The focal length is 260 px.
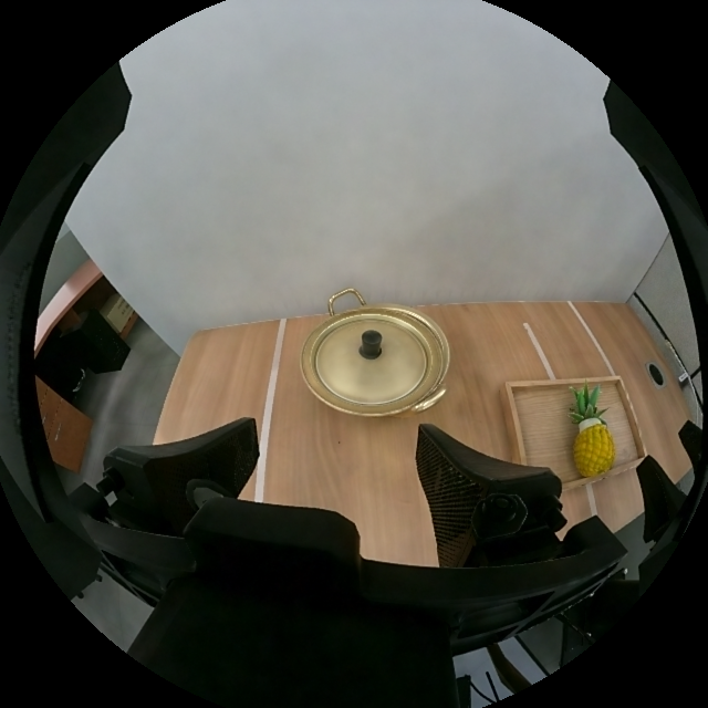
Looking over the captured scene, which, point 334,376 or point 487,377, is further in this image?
point 487,377

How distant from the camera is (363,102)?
0.594ft

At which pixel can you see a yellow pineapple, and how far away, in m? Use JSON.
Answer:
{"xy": [591, 459], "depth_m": 0.196}

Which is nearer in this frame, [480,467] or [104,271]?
[480,467]

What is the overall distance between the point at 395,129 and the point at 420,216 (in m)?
0.12

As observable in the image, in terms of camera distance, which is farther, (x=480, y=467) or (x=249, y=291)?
(x=249, y=291)

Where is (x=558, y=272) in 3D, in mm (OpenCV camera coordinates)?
(387, -154, 368)

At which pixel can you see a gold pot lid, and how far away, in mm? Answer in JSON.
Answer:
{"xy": [356, 381], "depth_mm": 277}

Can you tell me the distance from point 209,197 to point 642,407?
780 millimetres

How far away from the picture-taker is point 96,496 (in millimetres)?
44

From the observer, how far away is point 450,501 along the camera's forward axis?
0.220 feet

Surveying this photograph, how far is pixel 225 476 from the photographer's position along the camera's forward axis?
0.08 meters

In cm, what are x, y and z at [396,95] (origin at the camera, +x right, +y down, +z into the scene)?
(4.5, -27.1, 17.3)

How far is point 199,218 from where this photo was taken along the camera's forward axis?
28.4cm

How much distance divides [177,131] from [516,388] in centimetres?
55.3

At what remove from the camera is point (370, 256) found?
36.2 centimetres

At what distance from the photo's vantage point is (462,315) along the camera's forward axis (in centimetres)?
42.8

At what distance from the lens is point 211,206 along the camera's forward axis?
0.27 meters

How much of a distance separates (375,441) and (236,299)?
0.33 meters
